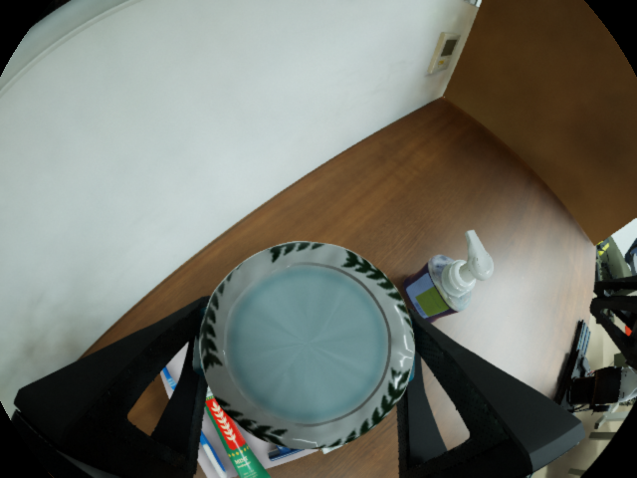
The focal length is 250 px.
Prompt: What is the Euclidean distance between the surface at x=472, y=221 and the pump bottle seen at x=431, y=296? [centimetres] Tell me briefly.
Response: Around 25.6 cm, point to point.

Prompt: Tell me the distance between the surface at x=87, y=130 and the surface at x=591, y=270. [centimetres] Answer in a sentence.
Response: They're about 112.4 cm apart.

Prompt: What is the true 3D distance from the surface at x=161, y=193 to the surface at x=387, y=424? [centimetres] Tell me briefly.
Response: Roughly 43.4 cm.

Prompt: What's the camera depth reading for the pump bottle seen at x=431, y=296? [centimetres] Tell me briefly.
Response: 30.2 cm from the camera.

